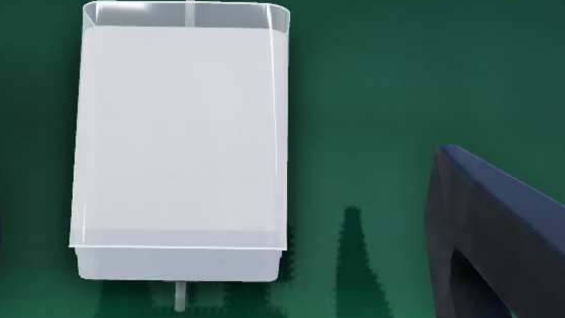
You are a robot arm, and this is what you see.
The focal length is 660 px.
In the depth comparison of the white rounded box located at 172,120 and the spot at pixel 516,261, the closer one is the spot at pixel 516,261.
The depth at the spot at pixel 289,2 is 14.8 centimetres.
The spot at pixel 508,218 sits 6.4 centimetres from the camera.
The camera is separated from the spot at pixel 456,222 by 8.0 centimetres.
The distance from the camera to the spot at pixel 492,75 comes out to 14.6 centimetres.
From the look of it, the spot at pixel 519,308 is 6.2 centimetres from the camera.
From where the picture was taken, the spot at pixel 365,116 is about 14.4 centimetres away.
